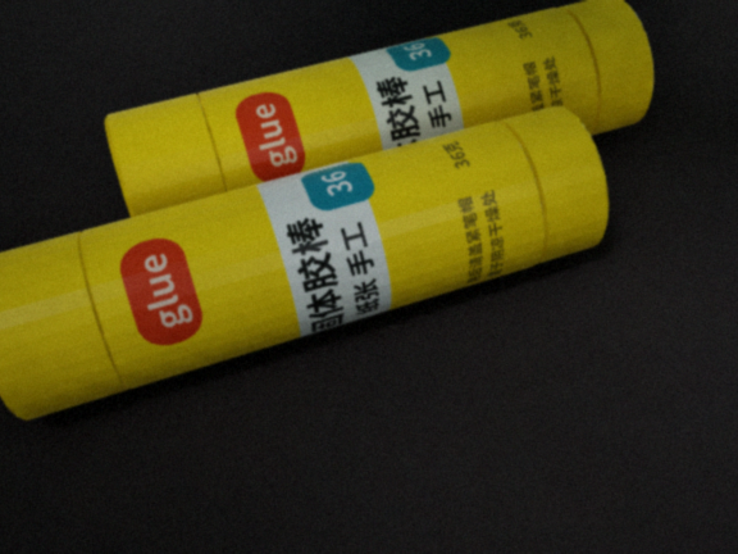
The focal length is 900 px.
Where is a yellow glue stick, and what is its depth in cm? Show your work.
Position in the image: (155, 318)
Edge pixels: (185, 203), (229, 359)
Size in pixels = sqrt((229 - 185)^2 + (359 - 203)^2) = 162 px
True size: about 3.0 cm
Distance from the camera = focal length * true size / size in pixels = 900 * 3.0 / 162 = 16.7 cm
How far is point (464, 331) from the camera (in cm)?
18.2
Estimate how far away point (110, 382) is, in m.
0.16
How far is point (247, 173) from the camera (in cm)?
17.9
